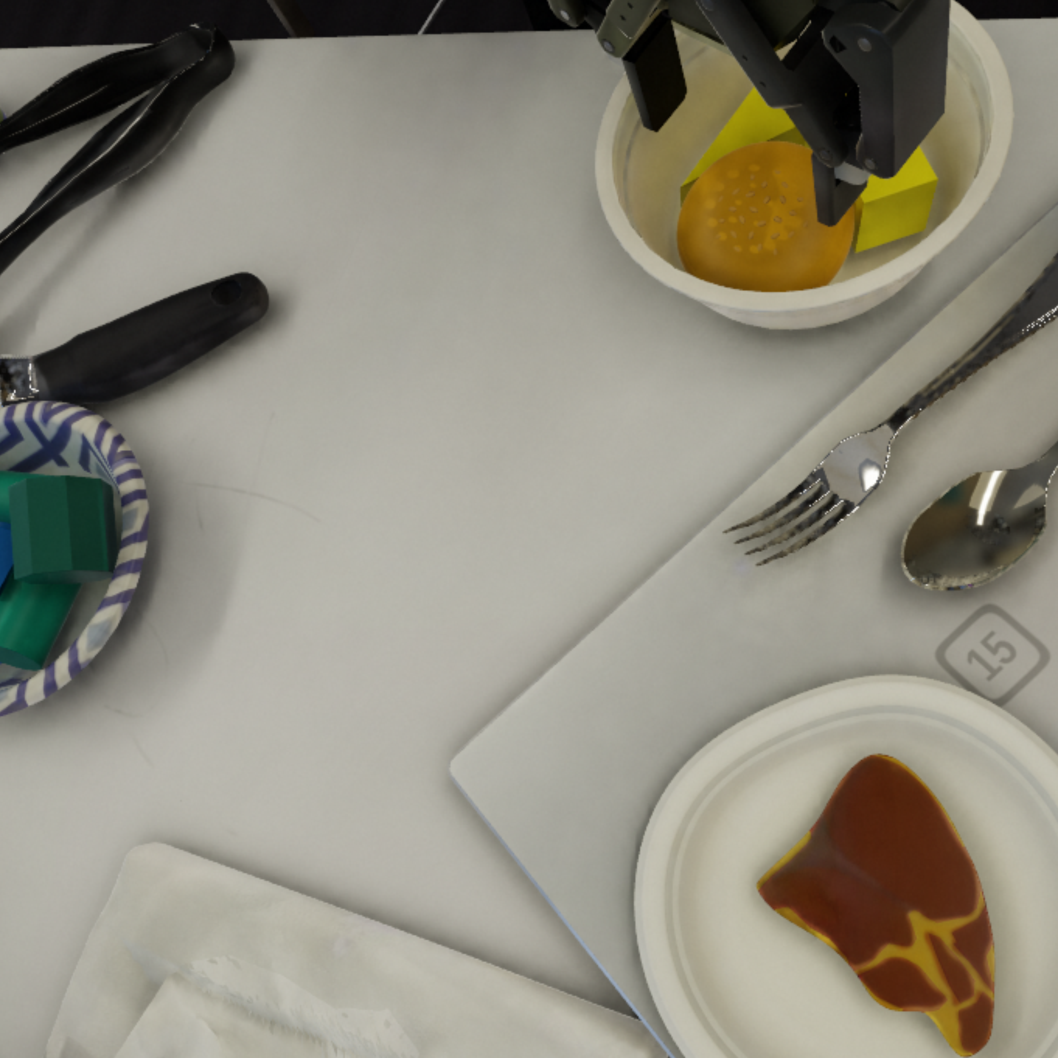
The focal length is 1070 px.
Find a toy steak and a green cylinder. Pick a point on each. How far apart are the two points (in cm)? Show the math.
Toy steak: pixel (908, 931), depth: about 33.8 cm
Green cylinder: pixel (17, 631), depth: about 45.6 cm
Offset in the image plane: about 35.6 cm
Depth offset = 45.6 - 33.8 = 11.8 cm
Distance = sqrt(offset in the image plane^2 + depth offset^2) = sqrt(35.6^2 + 11.8^2) = 37.5 cm
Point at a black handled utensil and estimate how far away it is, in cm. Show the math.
Location: (199, 314)
Edge pixels: (85, 331), (109, 402)
Size in pixels = sqrt((109 - 85)^2 + (402 - 331)^2) = 75 px
True size: about 3.5 cm
Distance = focal length * true size / size in pixels = 1070 * 3.5 / 75 = 49.9 cm
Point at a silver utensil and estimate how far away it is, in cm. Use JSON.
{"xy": [976, 519], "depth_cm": 38.3}
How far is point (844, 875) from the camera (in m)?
0.348
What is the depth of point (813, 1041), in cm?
34.6
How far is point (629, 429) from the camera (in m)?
0.453
